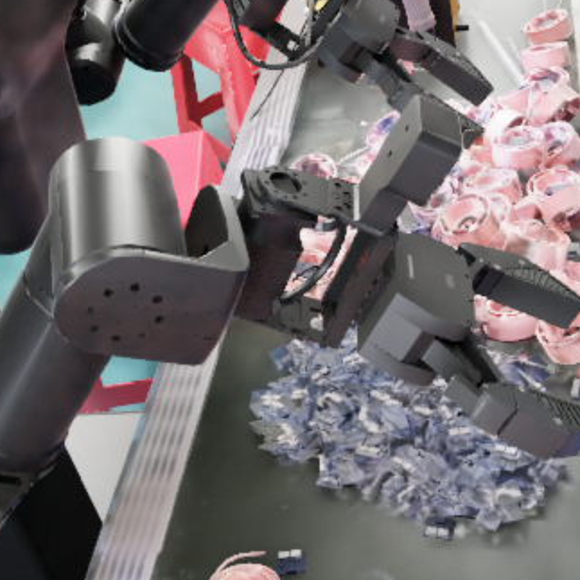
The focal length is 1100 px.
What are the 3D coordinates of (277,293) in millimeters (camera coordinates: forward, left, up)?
(686, 8, -2)

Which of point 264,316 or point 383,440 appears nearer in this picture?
point 264,316

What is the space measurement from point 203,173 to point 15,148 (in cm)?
93.0

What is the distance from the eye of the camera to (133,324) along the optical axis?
605 mm

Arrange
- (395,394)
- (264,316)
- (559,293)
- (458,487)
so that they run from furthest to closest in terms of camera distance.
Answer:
1. (395,394)
2. (458,487)
3. (559,293)
4. (264,316)

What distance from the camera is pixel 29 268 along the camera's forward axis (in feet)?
2.151

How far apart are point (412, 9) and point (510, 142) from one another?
25.3 centimetres

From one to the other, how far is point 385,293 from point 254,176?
0.106 m

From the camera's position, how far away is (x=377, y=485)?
35.29 inches

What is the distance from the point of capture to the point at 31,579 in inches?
51.40

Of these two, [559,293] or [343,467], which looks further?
[343,467]

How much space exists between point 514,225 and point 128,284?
511 mm

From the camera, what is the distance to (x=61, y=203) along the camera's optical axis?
62.7cm

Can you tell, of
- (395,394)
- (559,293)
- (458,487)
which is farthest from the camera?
(395,394)

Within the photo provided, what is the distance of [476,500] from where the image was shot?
855mm

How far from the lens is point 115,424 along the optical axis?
1.613 m

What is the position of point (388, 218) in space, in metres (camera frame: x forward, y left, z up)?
(0.645, -0.058, 0.042)

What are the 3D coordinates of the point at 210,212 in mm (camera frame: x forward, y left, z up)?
(656, 47, 46)

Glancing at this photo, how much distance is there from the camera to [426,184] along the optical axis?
62.2 cm

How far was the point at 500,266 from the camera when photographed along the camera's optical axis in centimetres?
75.0

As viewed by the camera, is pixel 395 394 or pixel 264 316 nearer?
pixel 264 316

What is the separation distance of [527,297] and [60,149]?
0.445m

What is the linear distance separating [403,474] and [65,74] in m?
0.457
